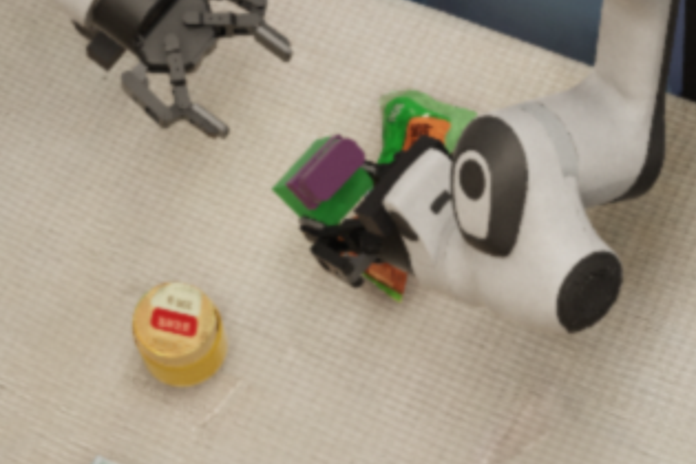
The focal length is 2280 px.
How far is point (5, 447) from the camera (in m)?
2.092
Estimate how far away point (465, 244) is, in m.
1.833
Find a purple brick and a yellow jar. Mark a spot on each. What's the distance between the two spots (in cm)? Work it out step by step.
Purple brick: pixel (323, 184), depth ≈ 196.9 cm
Yellow jar: pixel (213, 361), depth ≈ 207.0 cm
Offset in the image plane ≈ 18.8 cm
Depth offset = 207.0 − 196.9 = 10.1 cm
Straight-line distance = √(offset in the image plane² + depth offset²) = √(18.8² + 10.1²) = 21.3 cm
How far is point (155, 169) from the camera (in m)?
2.211
